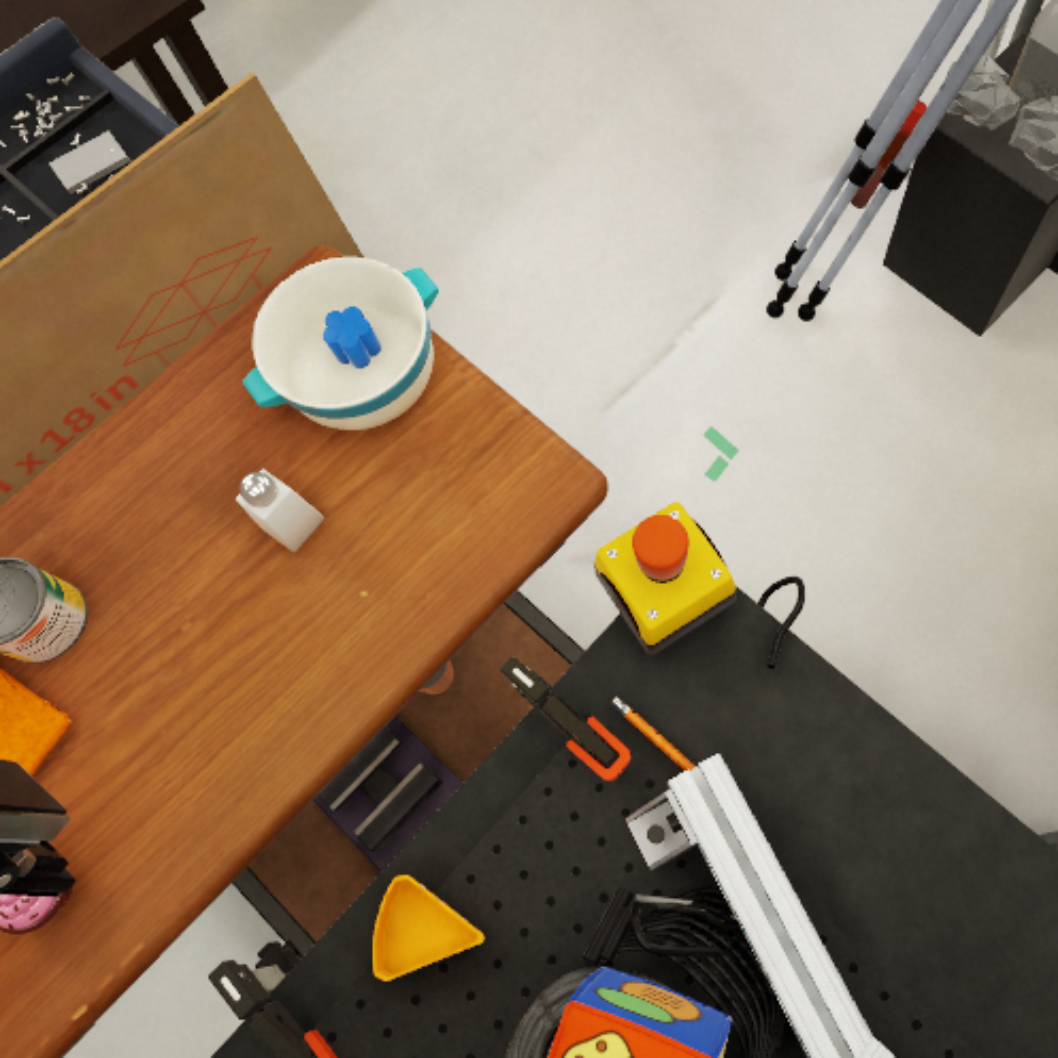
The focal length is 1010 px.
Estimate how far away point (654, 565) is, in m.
0.675
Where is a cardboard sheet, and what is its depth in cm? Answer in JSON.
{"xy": [164, 218], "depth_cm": 74.2}
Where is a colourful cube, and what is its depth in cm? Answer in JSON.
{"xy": [663, 1048], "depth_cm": 53.2}
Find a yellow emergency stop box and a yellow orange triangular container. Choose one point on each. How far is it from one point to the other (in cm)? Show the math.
Yellow emergency stop box: pixel (686, 590), depth: about 71.5 cm
Yellow orange triangular container: pixel (405, 935), depth: about 67.2 cm
Offset in the image plane: about 29.3 cm
Depth offset = 71.5 - 67.2 = 4.3 cm
Total distance = sqrt(offset in the image plane^2 + depth offset^2) = sqrt(29.3^2 + 4.3^2) = 29.6 cm
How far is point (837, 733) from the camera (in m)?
0.732
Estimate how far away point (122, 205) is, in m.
0.707
